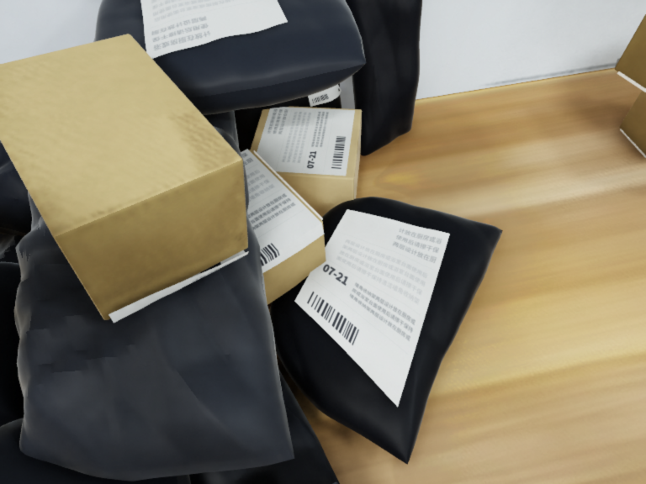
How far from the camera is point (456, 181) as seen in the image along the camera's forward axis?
50.0 cm

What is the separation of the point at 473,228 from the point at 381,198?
9.3 cm

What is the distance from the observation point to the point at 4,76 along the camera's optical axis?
231 mm

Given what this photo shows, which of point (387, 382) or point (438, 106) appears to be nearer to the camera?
point (387, 382)

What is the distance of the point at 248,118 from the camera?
0.48 m

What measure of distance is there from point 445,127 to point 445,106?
0.134 feet

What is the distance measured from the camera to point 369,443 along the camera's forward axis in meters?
0.35

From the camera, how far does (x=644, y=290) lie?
41.2 centimetres

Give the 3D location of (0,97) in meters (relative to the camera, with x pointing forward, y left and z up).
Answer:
(0.222, 0.164, 0.074)

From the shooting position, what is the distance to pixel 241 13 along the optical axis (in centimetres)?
33.4

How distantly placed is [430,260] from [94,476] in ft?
0.95

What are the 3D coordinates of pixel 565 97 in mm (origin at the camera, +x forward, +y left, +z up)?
(573, -319, 191)

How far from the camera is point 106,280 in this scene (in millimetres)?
213

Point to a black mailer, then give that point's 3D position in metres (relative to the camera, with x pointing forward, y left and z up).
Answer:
(422, 263), at (0.385, -0.088, -0.019)

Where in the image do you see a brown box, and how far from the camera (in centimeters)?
[135, 160], 20.7 centimeters

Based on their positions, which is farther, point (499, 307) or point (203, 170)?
point (499, 307)

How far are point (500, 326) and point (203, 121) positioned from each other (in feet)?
1.03

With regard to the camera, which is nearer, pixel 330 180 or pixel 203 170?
pixel 203 170

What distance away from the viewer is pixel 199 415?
0.776ft
